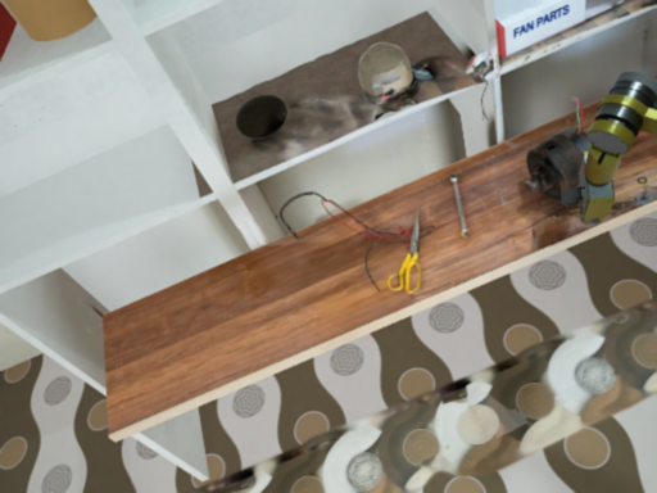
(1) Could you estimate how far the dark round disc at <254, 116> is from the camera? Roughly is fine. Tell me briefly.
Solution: It's roughly 1.3 m from the lens.
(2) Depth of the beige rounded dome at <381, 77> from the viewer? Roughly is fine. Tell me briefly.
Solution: Its depth is about 1.3 m.
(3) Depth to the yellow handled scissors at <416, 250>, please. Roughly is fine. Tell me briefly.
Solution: Somewhere near 1.3 m.
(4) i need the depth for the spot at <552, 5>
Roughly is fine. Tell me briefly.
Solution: 1.2 m or so.
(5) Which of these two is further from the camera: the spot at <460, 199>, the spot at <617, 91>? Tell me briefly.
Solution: The spot at <460, 199> is more distant.
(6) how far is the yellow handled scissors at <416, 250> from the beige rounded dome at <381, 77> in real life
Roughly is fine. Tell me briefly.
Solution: About 0.4 m apart.
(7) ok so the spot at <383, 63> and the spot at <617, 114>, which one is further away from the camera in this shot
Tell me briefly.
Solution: The spot at <383, 63> lies farther out.
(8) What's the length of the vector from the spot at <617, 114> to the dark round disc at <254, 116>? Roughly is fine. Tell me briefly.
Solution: I get 0.7 m.
